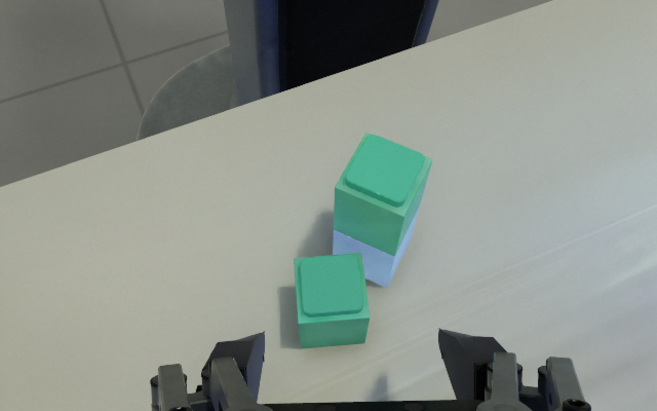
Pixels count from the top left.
Operator: Could you tell me the width of the green square brick at pixel (331, 281)?
a. 3 cm
b. 5 cm
Robot: a.
Operator: Depth to the green square brick at pixel (331, 281), please.
a. 38 cm
b. 56 cm
c. 26 cm
Robot: c.
